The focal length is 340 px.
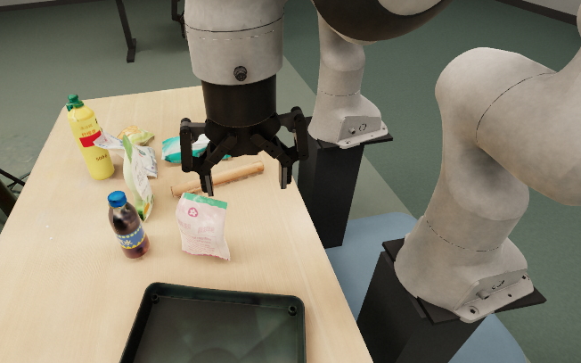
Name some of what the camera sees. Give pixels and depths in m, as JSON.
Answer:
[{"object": "wooden rolling pin", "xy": [235, 175], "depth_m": 0.842}, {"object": "yellow bottle", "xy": [82, 124], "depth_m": 0.711}, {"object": "cola bottle", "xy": [135, 235], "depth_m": 0.613}]

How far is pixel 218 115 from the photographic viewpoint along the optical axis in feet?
1.066

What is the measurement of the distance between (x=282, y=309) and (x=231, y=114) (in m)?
0.405

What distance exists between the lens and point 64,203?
75.7 centimetres

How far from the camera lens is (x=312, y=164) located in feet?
3.439

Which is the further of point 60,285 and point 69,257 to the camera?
point 69,257

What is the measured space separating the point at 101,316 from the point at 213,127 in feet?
1.467

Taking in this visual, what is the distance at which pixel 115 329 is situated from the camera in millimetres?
550

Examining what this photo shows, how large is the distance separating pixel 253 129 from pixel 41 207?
695 mm

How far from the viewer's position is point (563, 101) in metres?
0.390

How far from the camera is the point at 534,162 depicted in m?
0.402

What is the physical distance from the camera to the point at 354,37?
23.4 centimetres

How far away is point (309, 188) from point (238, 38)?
0.860m

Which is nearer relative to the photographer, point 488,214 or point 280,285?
point 488,214

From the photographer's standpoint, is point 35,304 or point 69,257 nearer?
point 35,304

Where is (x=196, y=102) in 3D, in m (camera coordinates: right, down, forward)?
(-0.342, -0.281, 1.157)

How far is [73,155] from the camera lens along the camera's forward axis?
0.900 metres

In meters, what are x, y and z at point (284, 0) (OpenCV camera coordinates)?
(-0.008, -0.151, 0.284)
